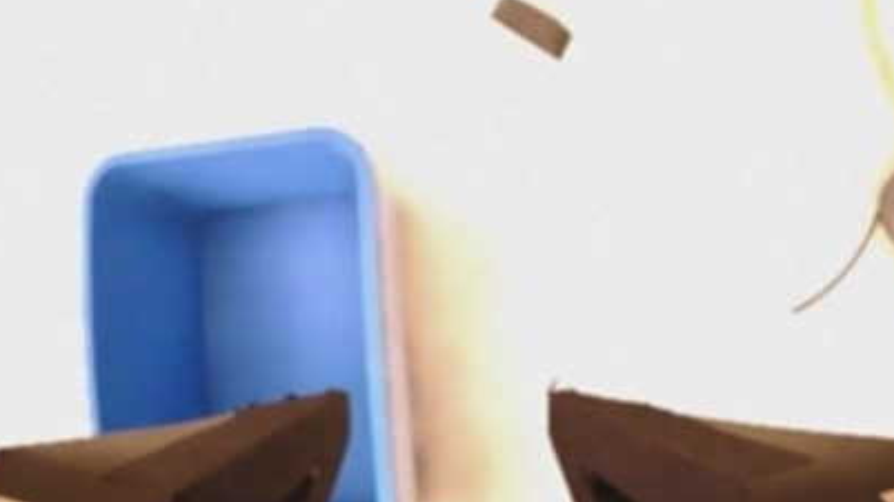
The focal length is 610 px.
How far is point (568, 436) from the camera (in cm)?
10.7
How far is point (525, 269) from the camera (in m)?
0.267
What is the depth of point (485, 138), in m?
0.282
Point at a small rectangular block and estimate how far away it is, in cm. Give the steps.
Position in the image: (521, 21)
Edges: (496, 3), (568, 46)
Size in pixels = √((568 − 496)² + (46 − 3)²) = 84 px
Physical size ≈ 4.0 cm
Depth = focal length × physical size / size in pixels = 610 × 4.0 / 84 = 29.0 cm
